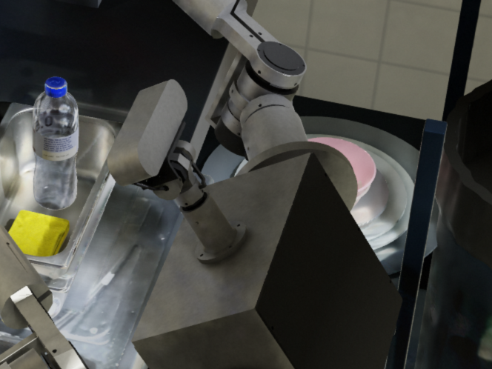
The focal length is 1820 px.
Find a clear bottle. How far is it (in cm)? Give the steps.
Position in the image: (46, 132)
Edges: (33, 150), (77, 150)
Size in the image = 77 - 33 = 44 px
Real size ~ 6.2 cm
Distance from the camera = focal length * real size / size in the image = 1820 * 6.2 / 44 = 256.5 cm
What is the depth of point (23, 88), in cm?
291.4
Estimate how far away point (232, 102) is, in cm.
245.2
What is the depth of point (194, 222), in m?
2.078
